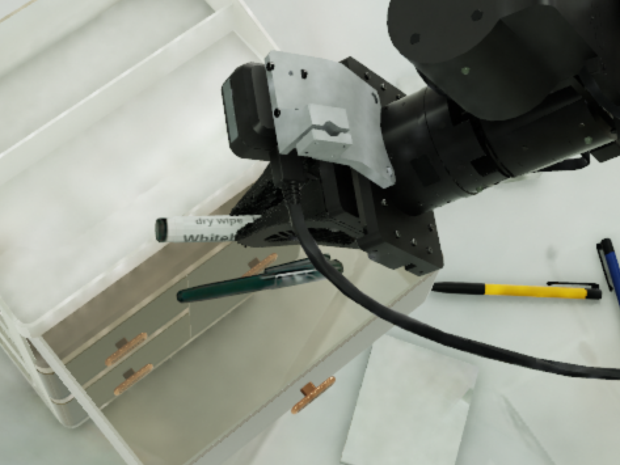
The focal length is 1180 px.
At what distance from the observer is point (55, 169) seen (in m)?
0.695

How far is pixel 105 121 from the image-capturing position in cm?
71.0

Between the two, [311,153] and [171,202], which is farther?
[171,202]

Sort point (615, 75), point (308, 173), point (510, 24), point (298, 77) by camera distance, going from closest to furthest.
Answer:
point (510, 24)
point (615, 75)
point (298, 77)
point (308, 173)

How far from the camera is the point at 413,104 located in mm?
568

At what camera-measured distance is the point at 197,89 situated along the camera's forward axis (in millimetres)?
724

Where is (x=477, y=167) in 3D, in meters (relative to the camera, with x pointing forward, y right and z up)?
(0.560, 0.079, 0.031)

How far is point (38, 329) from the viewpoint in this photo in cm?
64.7

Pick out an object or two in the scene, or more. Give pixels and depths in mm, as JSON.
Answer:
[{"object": "white marker", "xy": [194, 231], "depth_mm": 628}, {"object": "white rectangular block", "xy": [417, 383], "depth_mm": 860}, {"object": "dark green pen", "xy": [285, 271], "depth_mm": 731}]

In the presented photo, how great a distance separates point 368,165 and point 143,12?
0.260 metres

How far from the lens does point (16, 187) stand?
688mm

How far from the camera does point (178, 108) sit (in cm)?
71.7

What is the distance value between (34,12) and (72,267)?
0.152m

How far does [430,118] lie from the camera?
0.557m

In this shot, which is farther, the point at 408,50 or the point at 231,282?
the point at 231,282

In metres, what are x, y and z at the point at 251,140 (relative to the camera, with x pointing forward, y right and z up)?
(0.532, -0.027, 0.041)

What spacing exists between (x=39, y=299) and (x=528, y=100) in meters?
0.304

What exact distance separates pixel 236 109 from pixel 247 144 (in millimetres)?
18
